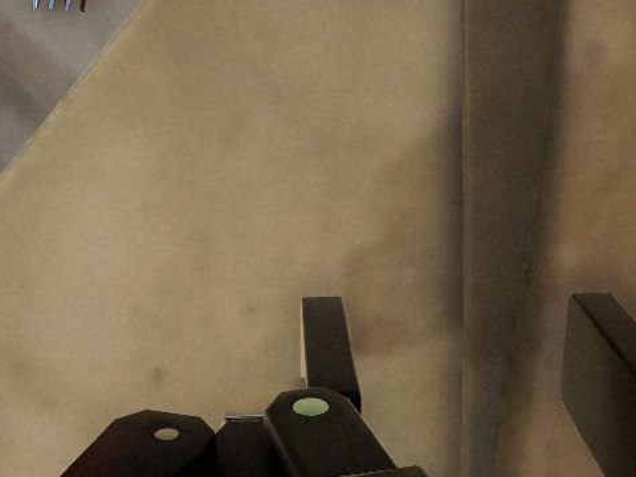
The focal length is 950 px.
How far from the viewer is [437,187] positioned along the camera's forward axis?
0.173m

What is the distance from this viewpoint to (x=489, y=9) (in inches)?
6.33

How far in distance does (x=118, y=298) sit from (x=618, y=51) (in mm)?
100

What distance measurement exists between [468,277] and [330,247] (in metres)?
0.026

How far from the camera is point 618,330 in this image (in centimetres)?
15.2

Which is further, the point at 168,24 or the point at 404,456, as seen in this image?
the point at 404,456

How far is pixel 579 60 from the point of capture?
0.549 ft

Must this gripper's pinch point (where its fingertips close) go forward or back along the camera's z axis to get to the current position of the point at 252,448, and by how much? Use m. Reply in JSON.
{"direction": "back", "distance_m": 0.048}

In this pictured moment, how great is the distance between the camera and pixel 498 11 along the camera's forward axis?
16.1 cm

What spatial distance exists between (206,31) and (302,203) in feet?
0.115

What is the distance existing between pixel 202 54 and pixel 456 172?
5.0 cm

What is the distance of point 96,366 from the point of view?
18.2 centimetres

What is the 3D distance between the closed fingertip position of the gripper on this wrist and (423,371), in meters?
0.015

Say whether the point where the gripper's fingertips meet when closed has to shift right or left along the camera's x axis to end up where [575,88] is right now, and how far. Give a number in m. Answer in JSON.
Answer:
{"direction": "right", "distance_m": 0.021}

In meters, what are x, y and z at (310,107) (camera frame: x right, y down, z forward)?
(-0.001, -0.023, 0.168)

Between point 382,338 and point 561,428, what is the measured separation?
40mm

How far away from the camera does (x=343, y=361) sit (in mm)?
141

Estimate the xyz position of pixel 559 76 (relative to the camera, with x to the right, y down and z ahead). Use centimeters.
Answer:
(4.2, -2.8, 16.8)

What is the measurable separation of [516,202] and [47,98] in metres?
0.210

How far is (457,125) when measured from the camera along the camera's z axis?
170mm

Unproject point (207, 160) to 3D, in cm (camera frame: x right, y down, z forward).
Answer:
(-2.0, -1.4, 17.1)

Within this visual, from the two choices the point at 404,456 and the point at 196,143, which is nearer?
the point at 196,143

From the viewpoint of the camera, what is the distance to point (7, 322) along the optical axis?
0.179 metres

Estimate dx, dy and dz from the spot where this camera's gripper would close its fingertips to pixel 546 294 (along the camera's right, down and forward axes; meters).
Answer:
(0.019, -0.008, 0.009)
